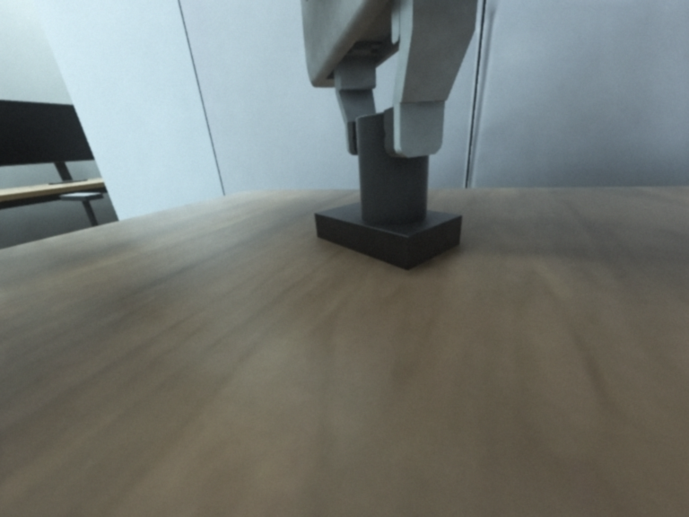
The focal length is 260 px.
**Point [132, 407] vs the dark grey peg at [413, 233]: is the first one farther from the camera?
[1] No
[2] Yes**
[1] No

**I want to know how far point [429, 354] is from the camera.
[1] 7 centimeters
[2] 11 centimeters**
[1] 7 centimeters

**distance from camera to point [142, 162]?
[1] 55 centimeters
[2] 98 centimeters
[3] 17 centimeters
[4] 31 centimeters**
[1] 55 centimeters

